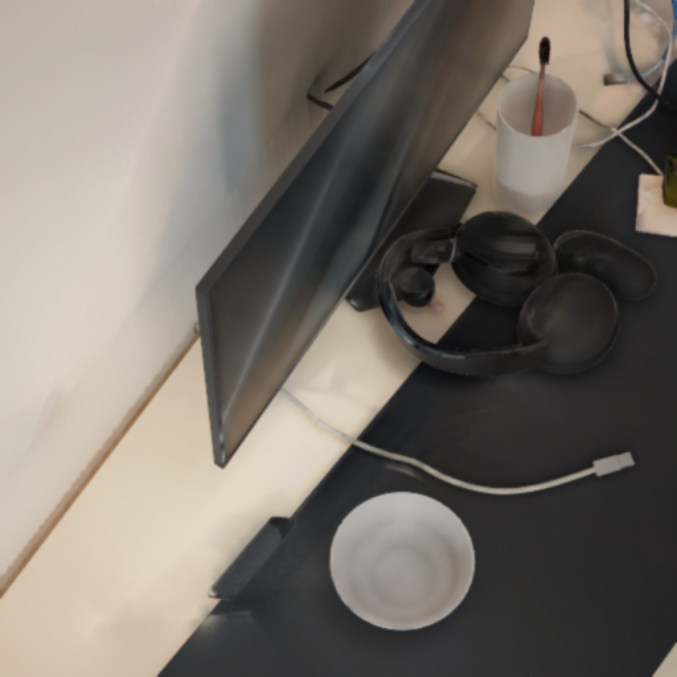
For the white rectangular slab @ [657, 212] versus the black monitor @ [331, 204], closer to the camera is the black monitor.
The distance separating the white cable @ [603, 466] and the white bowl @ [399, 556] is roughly 0.20m.
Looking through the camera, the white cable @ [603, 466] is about 1.61m away.
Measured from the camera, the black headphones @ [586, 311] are 1.65m away.
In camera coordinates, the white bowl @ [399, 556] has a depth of 1.58m.
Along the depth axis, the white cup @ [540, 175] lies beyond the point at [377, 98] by 0.25m.
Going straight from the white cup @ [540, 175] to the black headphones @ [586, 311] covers 0.14m.
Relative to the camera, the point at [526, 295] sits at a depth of 1.68m.
